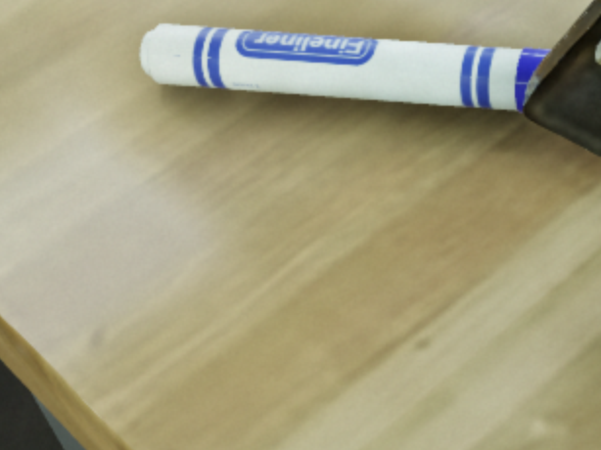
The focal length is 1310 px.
How far back is the point at (190, 94) relative to the point at (506, 286), as seen by the camera? 61 millimetres
Give me the depth of the point at (206, 300). 271 millimetres
Which lies at the greater depth: the point at (513, 308) or the point at (527, 18)? The point at (527, 18)
Tell me how far into the scene the white marker located at (165, 47) sits, measured from the camera. 311 millimetres
From where this photo was taken, how far away is the point at (71, 302)? 278 millimetres
How far from the camera would you say the point at (562, 265) is? 258 millimetres
